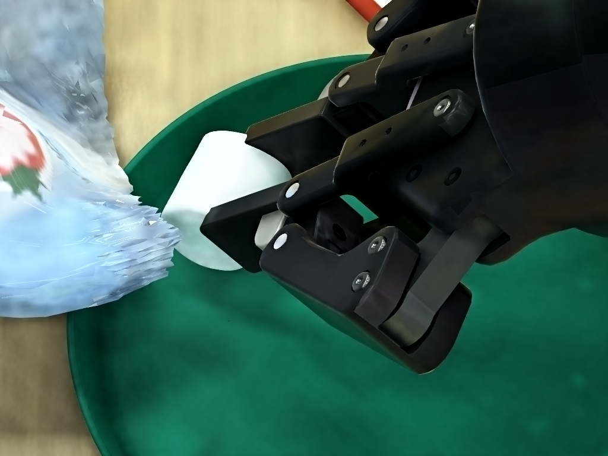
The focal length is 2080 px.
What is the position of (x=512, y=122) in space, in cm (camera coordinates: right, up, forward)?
(4.5, 2.3, 44.8)

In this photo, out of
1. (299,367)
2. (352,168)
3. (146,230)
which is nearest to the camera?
(352,168)

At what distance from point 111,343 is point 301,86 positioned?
3.97 inches

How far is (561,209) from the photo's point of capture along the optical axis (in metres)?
0.457

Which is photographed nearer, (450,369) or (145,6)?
(450,369)

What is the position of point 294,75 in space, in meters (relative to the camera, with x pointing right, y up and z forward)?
(-0.003, 0.046, 0.626)

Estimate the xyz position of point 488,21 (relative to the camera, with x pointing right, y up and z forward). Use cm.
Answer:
(4.0, 4.5, 45.3)

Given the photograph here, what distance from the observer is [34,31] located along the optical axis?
2.043 ft

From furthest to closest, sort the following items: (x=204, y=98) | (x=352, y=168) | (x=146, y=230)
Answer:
(x=204, y=98) > (x=146, y=230) > (x=352, y=168)

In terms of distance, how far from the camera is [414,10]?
54.3 cm

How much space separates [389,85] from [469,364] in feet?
0.333

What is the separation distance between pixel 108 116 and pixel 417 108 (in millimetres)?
172

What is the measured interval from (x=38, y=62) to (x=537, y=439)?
0.619 feet

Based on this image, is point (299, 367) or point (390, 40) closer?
point (390, 40)

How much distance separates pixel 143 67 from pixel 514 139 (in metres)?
0.226

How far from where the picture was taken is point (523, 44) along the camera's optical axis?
443 millimetres

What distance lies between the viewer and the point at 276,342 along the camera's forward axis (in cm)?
59.1

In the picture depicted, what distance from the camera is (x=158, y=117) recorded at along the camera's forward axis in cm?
64.2

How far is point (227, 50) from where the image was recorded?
65.7 cm

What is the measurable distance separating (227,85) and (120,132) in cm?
3.7

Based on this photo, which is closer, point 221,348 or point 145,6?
point 221,348

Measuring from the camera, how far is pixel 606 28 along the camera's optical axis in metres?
0.425

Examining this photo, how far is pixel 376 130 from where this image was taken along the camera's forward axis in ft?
1.647
